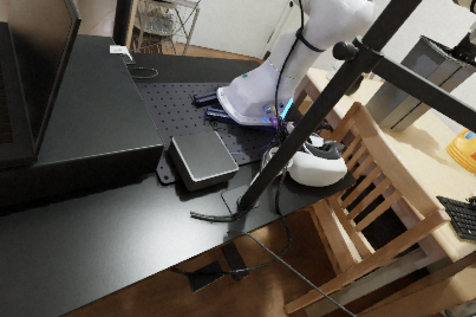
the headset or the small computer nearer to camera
the small computer

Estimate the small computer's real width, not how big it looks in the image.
12.2 centimeters

